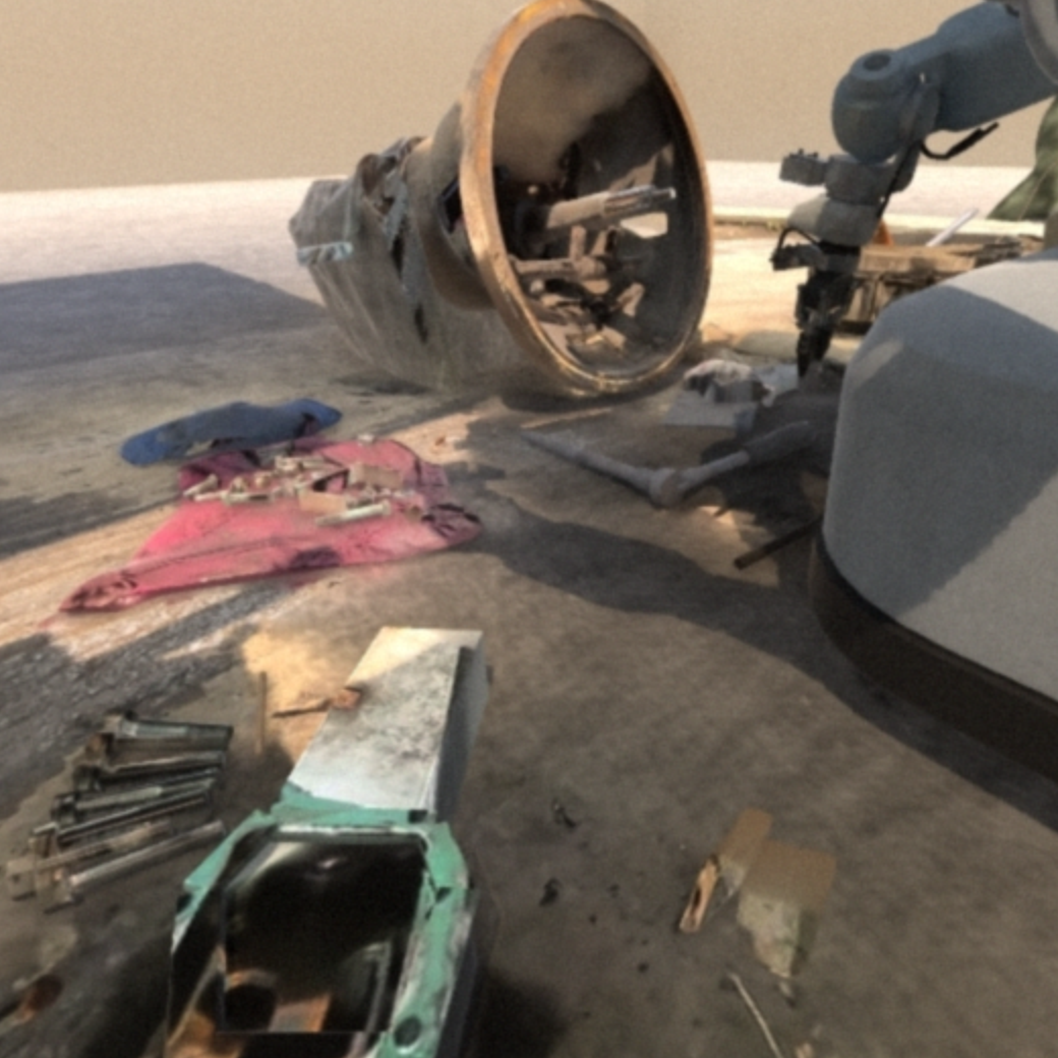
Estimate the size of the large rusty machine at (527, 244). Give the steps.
True size ≈ 62.9 cm
Edges: (382, 369), (687, 109)
Size in the image = √((687 - 382)² + (369 - 109)²) = 401 px
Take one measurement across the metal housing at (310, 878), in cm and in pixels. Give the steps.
True size ≈ 11.8 cm
Edges: (193, 872), (476, 887)
Size in the image = √((476 - 193)² + (887 - 872)²) = 283 px
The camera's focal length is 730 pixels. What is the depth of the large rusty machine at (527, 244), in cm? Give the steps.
Depth = focal length · true size / size in the image = 730 · 62.9 / 401 = 114.5 cm
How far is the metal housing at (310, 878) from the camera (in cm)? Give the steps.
Depth = focal length · true size / size in the image = 730 · 11.8 / 283 = 30.4 cm
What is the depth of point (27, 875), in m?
0.363
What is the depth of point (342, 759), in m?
0.362
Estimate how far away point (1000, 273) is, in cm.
47.0
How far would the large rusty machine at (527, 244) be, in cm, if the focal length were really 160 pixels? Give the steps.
Depth = focal length · true size / size in the image = 160 · 62.9 / 401 = 25.1 cm
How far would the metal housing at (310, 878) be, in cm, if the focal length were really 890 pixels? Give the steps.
Depth = focal length · true size / size in the image = 890 · 11.8 / 283 = 37.1 cm
